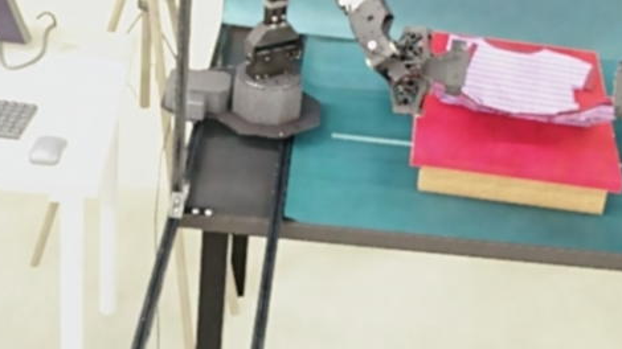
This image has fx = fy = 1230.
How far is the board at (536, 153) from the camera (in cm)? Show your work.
Physical span ≈ 37.0 cm
Opposite edges: (412, 137), (619, 165)
Apparent span = sqrt((619 - 412)^2 + (165 - 137)^2) = 209 px
Distance from the camera = focal length * physical span / apparent span = 1230 * 37.0 / 209 = 217.8 cm
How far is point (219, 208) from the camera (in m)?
2.08
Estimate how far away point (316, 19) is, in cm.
267.3
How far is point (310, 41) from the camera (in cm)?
265.5
